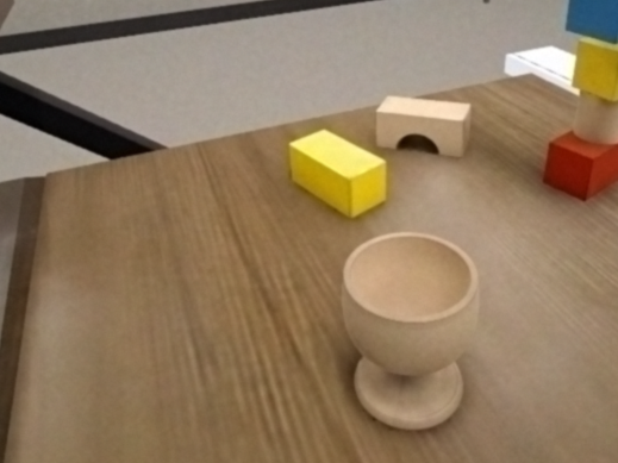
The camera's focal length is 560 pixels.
Input: Where along the depth axis is the red block at column 584, row 175, counting from the camera?
[A] 12.8 inches
[B] 8.4 inches
Output: A
Input: Of the long yellow block at column 348, row 166 and the cup at column 410, row 339, which has the smaller depth?
[A] the long yellow block
[B] the cup
Output: B
Input: Which is further into the scene, the blue block at column 613, row 12 or the natural wood cylinder?
[A] the blue block
[B] the natural wood cylinder
Output: B
